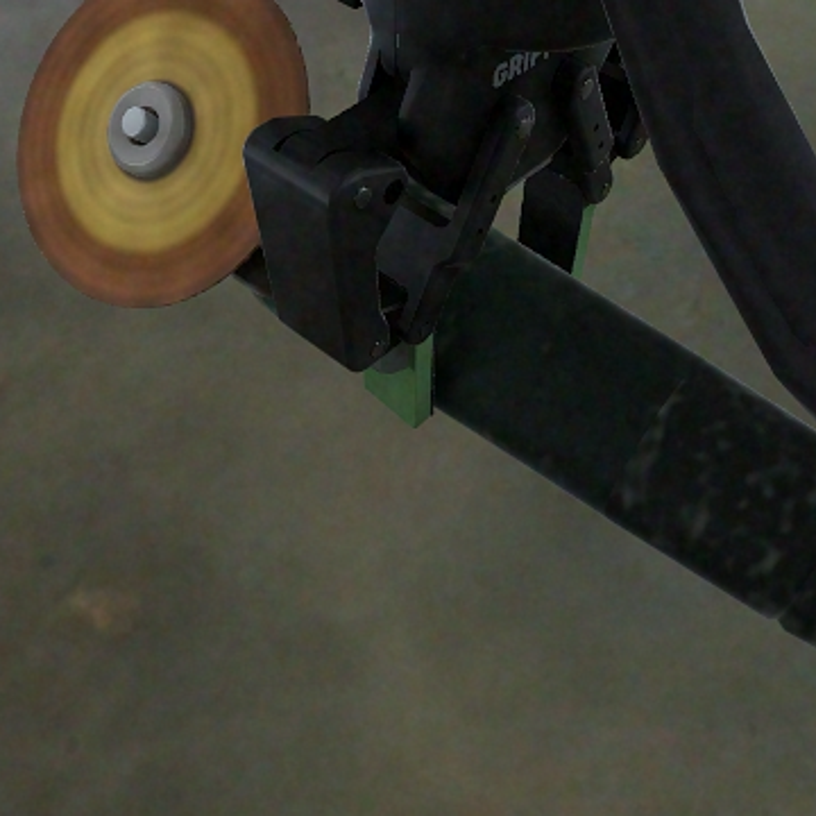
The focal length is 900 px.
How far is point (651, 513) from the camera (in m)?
0.246
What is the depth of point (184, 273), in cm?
26.9
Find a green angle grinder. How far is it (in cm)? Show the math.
Location: (703, 508)
Edges: (637, 536), (736, 378)
Size in the image = √((736 - 637)² + (536 - 378)²) = 186 px
True size ≈ 5.2 cm
Distance = focal length × true size / size in the image = 900 × 5.2 / 186 = 25.2 cm
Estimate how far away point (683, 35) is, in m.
0.142
